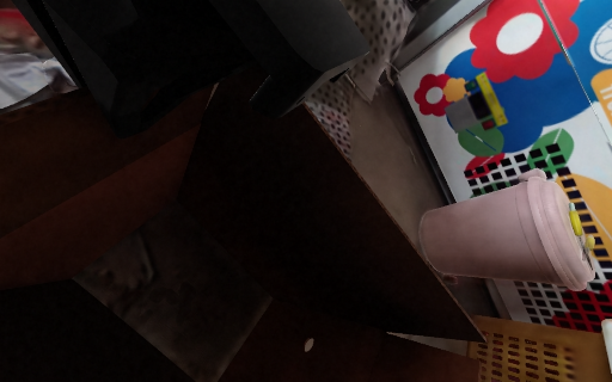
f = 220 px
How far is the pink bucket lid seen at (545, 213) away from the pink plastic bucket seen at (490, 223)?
Just about 10.6 centimetres.

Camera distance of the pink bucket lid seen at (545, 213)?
The pink bucket lid seen at (545, 213) sits about 49.9 centimetres away.

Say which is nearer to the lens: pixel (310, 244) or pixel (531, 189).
The closer one is pixel (310, 244).

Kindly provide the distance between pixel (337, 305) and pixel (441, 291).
12.6 centimetres

